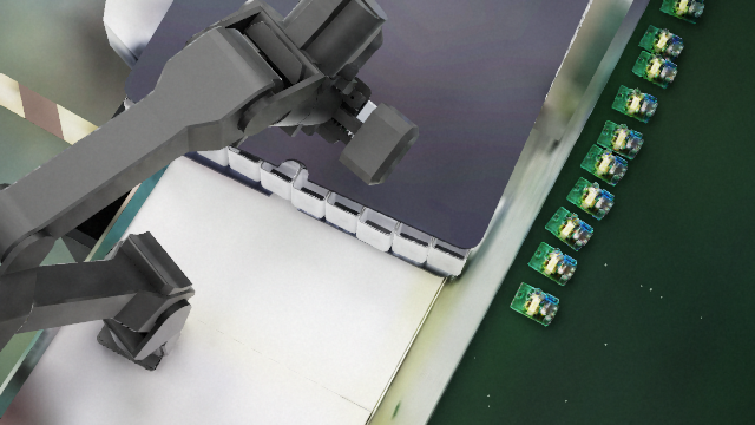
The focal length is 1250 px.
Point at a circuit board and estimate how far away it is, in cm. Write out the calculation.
Pixel: (632, 144)
Edges: (603, 130), (640, 148)
Apparent span = sqrt((640 - 603)^2 + (148 - 130)^2) = 41 px
True span: about 4.3 cm
Depth = focal length * true span / apparent span = 1250 * 4.3 / 41 = 131.1 cm
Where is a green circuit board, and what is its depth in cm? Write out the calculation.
Pixel: (540, 302)
Edges: (516, 293), (555, 314)
Apparent span = sqrt((555 - 516)^2 + (314 - 293)^2) = 44 px
True span: about 4.4 cm
Depth = focal length * true span / apparent span = 1250 * 4.4 / 44 = 125.0 cm
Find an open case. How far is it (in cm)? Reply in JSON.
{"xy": [287, 171], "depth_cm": 126.3}
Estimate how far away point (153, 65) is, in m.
1.25
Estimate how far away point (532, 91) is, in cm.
126.9
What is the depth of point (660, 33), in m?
1.37
